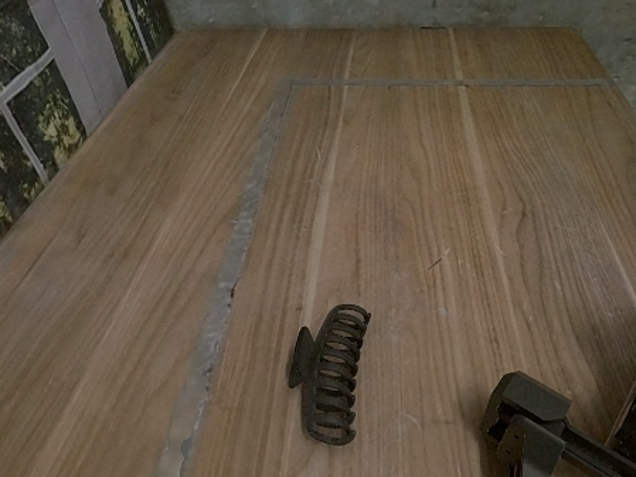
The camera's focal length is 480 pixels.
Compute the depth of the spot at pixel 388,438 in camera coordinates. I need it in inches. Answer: Maybe 13.4 inches.
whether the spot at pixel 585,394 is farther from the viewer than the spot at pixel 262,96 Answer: no
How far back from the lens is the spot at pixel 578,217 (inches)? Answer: It's roughly 19.7 inches from the lens.
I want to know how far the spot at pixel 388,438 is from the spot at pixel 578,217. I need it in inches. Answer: 12.5 inches or so.
